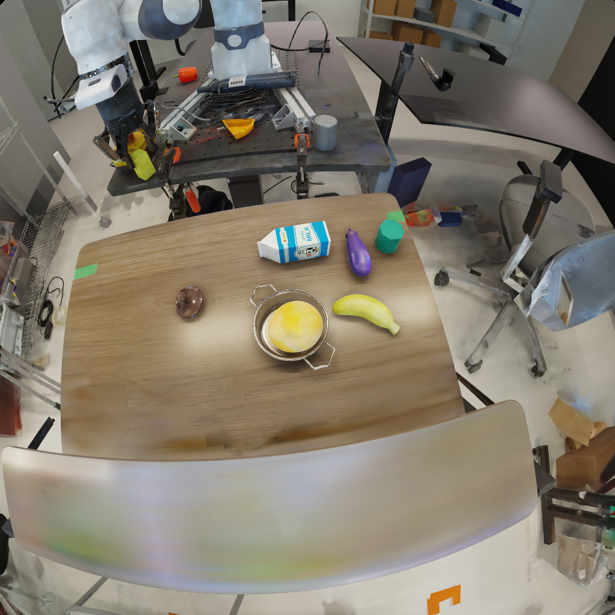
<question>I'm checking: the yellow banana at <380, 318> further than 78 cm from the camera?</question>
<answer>Nope</answer>
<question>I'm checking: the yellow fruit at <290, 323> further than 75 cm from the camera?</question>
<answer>Nope</answer>
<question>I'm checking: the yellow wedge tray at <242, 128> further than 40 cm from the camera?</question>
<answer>Yep</answer>
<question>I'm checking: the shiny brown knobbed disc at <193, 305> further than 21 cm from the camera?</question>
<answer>Yep</answer>
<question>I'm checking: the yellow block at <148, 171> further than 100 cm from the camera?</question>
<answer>Nope</answer>
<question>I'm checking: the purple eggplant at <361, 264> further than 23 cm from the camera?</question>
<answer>Yep</answer>
